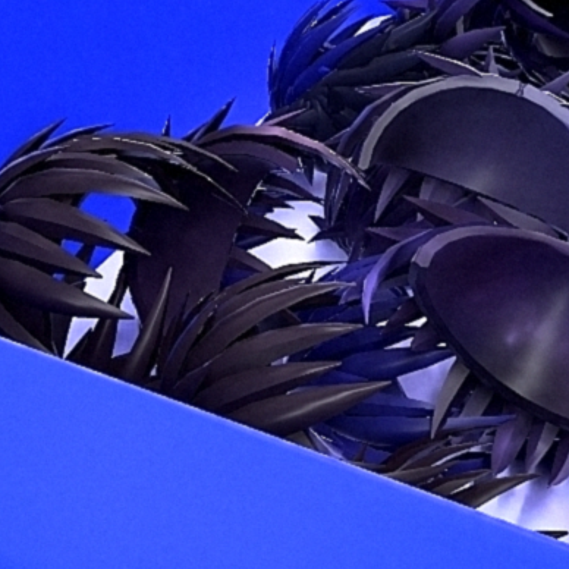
<question>does the surface at (x=395, y=32) sit further than 110mm away from the lens
(Y/N)</question>
<answer>Y.</answer>
<question>Which is the closer of the two, the surface at (x=506, y=148) or the surface at (x=135, y=100)? Answer in a sentence.</question>
<answer>Between the surface at (x=506, y=148) and the surface at (x=135, y=100), the lens is nearest to the surface at (x=506, y=148).</answer>
<question>I need to know which is nearer the camera, the surface at (x=250, y=162) or the surface at (x=361, y=21). Answer in a sentence.</question>
<answer>Of the surface at (x=250, y=162) and the surface at (x=361, y=21), nearest the camera position is the surface at (x=250, y=162).</answer>
